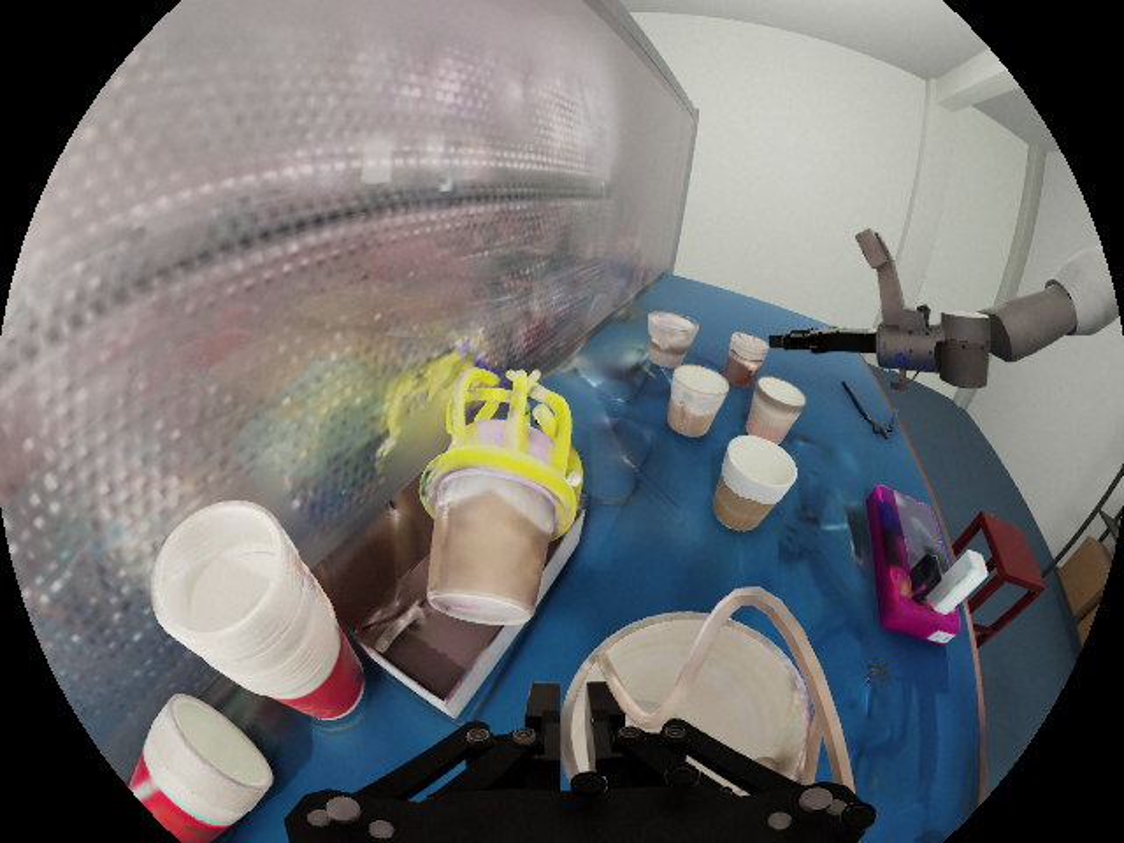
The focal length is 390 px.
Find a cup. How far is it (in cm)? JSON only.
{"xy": [487, 562], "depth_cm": 17.5}
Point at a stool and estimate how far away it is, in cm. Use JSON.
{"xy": [991, 527], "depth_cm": 67.5}
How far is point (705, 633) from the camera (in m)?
0.061
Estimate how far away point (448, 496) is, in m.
0.201
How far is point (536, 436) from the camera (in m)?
0.230
